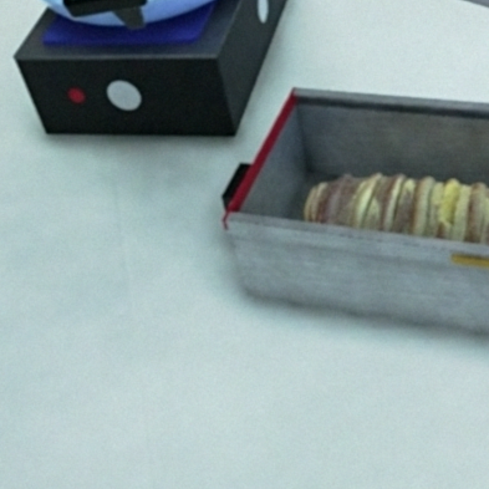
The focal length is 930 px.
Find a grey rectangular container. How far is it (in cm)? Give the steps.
Location: (465, 130)
Endpoints: (403, 319), (439, 98)
Apparent size = √((439 − 403)² + (319 − 98)²) = 224 px
True size ≈ 14.4 cm
Distance from the camera = focal length × true size / apparent size = 930 × 14.4 / 224 = 59.8 cm
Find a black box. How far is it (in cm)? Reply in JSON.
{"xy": [222, 56], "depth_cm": 67.3}
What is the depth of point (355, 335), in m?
0.565
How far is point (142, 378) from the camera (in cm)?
56.9
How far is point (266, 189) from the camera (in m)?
0.599
